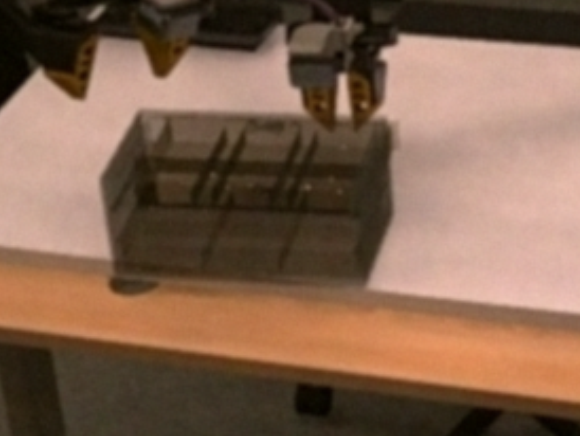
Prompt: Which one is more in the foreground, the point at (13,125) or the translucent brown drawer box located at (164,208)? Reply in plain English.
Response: Looks like the translucent brown drawer box located at (164,208).

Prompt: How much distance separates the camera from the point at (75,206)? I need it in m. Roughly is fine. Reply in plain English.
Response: It's 2.1 m away.

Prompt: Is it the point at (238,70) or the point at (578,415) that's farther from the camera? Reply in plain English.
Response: Farther: the point at (238,70)

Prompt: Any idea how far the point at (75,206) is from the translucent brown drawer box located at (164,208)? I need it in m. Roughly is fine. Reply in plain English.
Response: About 0.2 m, straight-line.

